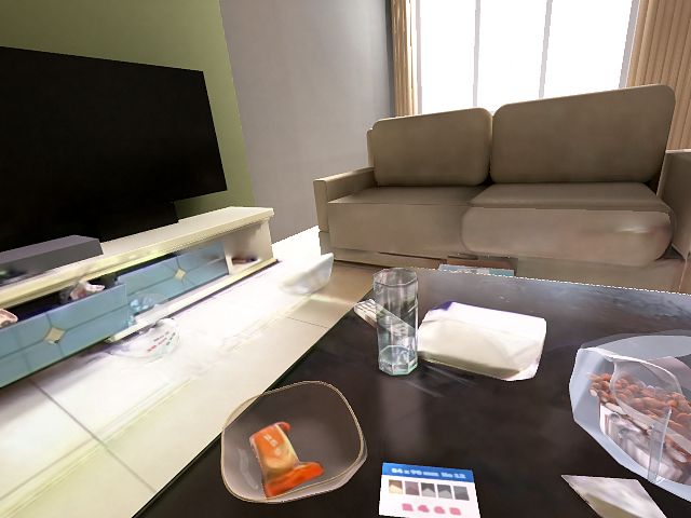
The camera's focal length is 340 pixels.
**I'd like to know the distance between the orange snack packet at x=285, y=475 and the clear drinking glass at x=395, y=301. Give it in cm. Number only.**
23.8

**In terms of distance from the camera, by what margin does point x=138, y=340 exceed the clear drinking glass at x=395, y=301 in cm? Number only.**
97.7

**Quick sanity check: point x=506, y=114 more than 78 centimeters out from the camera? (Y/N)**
Y

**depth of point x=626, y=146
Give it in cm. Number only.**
161.3

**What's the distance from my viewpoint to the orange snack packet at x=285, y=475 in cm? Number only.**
34.2

